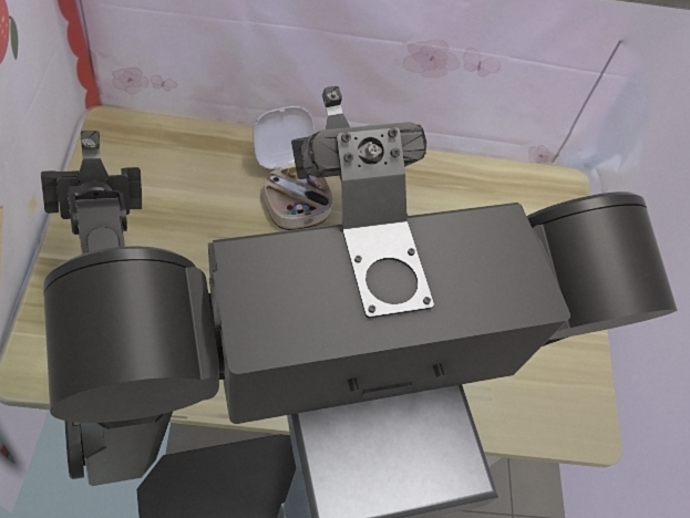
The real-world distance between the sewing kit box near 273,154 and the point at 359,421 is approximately 780mm.
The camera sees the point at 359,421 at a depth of 588mm.
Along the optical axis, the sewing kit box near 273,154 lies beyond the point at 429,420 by 682mm.
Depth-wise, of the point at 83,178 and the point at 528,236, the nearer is the point at 528,236.
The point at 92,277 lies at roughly 491mm from the camera.
